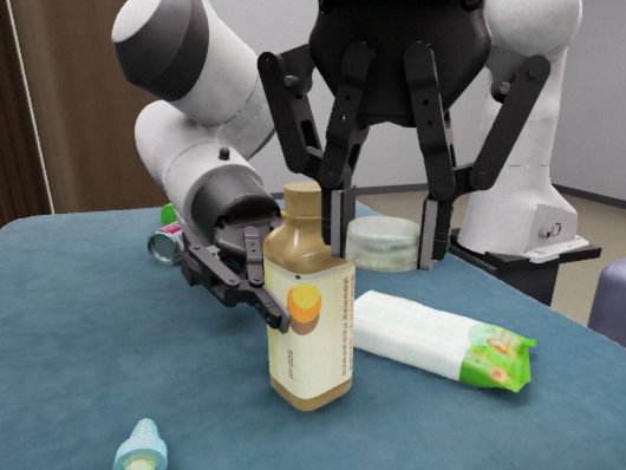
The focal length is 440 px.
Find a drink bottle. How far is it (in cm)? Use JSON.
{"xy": [311, 295], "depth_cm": 32.4}
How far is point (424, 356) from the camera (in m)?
0.416
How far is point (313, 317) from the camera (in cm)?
33.1
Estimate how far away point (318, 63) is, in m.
0.210
